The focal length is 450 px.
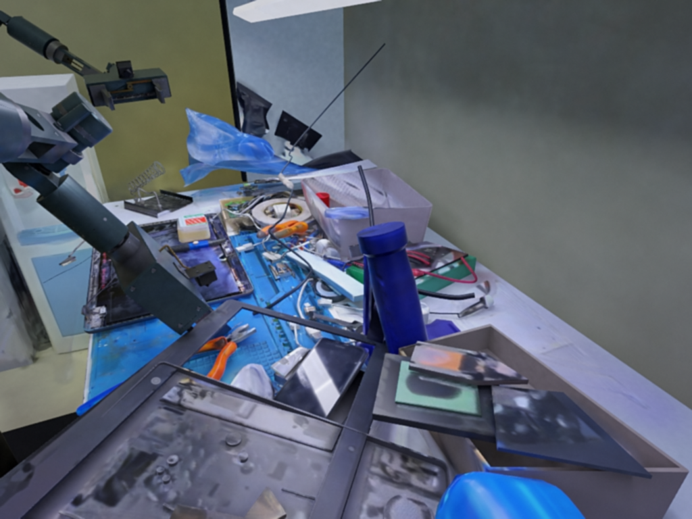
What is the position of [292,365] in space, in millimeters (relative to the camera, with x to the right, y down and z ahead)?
(-64, 126, 535)

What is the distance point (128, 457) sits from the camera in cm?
37.0

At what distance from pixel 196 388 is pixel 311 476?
0.15 meters

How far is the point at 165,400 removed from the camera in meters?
0.42

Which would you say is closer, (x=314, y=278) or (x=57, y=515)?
(x=57, y=515)

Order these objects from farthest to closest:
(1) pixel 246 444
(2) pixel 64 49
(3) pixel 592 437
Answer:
(2) pixel 64 49 → (1) pixel 246 444 → (3) pixel 592 437

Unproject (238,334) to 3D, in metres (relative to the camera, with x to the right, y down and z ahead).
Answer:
(-0.141, 0.098, 0.588)

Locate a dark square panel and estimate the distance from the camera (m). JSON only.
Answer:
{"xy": [422, 382], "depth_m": 0.414}

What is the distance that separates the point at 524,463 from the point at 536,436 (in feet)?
0.18

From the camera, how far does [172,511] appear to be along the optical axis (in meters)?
0.34

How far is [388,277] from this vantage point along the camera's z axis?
0.48m

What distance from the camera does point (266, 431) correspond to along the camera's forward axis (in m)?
0.41

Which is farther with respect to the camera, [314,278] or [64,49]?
[64,49]

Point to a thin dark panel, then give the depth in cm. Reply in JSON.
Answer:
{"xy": [561, 438], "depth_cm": 35.4}

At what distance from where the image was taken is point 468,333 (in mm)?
500

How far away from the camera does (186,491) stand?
13.79 inches

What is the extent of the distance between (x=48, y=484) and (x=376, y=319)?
33.9cm

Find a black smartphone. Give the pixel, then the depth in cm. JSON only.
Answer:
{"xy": [317, 397], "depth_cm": 47.5}

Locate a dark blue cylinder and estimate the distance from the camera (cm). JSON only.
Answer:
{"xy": [382, 322], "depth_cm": 50.2}

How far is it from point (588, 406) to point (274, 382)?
33.1 cm

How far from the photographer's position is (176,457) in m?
0.37
